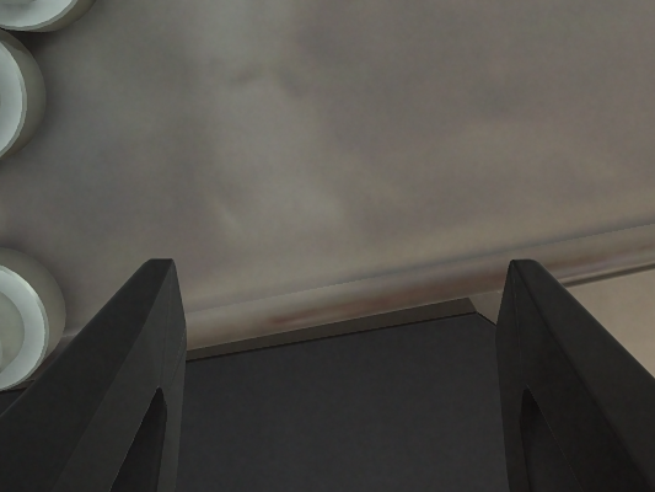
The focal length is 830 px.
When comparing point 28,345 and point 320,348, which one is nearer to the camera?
point 28,345

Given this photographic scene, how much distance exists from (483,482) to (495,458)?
2.5 cm

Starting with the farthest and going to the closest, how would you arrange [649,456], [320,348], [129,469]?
[320,348]
[129,469]
[649,456]

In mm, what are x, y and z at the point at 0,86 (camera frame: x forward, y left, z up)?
(163, 64, 31)

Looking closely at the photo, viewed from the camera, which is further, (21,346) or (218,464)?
(218,464)

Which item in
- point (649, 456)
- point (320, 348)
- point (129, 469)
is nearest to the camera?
point (649, 456)

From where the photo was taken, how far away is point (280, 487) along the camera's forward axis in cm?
72.6

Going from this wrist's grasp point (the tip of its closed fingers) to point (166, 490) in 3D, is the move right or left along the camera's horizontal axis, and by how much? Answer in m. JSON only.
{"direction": "left", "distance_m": 0.020}

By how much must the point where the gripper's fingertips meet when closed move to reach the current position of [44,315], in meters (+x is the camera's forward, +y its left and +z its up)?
(0.074, 0.061, -0.009)

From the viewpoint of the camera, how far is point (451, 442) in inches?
28.25

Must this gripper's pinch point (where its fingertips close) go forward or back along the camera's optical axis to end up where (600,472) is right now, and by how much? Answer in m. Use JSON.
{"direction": "back", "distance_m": 0.034}

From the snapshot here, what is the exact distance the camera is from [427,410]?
0.71m

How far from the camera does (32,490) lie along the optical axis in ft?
0.19

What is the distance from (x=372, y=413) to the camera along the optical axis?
711 mm

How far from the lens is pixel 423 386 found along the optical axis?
70.6 cm

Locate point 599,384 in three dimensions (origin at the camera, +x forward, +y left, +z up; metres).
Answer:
(0.070, -0.023, -0.012)

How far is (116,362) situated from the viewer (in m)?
0.07

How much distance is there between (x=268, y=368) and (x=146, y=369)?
2.054 feet

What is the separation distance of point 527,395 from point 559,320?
0.01 metres

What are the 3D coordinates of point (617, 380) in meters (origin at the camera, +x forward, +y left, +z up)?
(0.071, -0.025, -0.011)

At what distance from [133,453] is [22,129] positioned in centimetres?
9.8

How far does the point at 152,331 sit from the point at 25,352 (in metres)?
0.10

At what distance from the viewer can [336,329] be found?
71.3 cm

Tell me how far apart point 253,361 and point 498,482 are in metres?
0.24

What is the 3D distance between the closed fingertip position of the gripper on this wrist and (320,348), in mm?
602

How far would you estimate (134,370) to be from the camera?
0.256ft

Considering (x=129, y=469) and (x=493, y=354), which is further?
(x=493, y=354)
